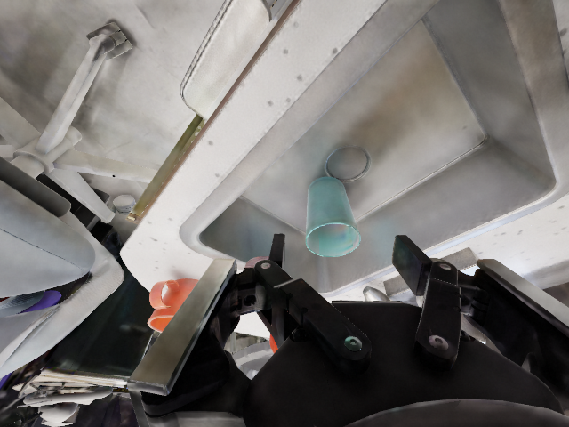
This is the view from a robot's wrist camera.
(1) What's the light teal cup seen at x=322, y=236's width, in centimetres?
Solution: About 4 cm.
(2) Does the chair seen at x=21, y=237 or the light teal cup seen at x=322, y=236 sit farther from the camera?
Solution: The chair is deeper.
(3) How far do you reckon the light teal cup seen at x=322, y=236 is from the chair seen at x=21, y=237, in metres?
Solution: 0.46 m or so.
